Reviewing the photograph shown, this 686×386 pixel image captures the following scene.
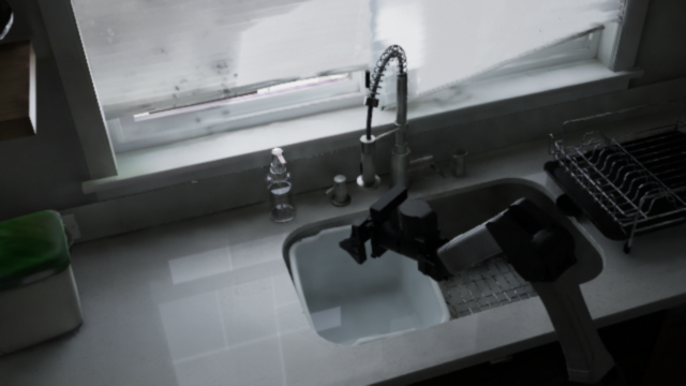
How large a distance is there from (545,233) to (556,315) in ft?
0.46

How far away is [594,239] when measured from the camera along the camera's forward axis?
1.74 m

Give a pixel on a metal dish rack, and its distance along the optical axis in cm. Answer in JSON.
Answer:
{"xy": [627, 251], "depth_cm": 169.0}

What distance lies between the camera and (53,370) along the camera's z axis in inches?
58.57

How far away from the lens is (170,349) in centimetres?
152.2

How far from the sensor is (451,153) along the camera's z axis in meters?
1.92

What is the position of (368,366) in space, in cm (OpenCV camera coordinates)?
(5.0, 34.3, 147.2)

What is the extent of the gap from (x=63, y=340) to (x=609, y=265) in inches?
47.17

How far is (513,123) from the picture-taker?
201.1cm

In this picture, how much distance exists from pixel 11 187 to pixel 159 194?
325mm

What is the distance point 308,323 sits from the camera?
1565 millimetres

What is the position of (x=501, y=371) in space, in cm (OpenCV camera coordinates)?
(33.8, 38.2, 159.0)

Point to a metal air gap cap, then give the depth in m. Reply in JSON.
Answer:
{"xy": [461, 172], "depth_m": 1.933}

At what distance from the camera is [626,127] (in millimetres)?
2107

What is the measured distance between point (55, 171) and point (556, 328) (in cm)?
112.1

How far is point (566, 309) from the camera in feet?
3.96

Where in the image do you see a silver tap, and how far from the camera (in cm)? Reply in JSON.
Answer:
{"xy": [398, 158], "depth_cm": 183.7}

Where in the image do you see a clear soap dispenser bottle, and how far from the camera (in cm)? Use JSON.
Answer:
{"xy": [283, 195], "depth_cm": 177.1}

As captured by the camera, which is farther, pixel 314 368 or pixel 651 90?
pixel 651 90

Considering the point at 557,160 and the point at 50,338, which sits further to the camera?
the point at 557,160
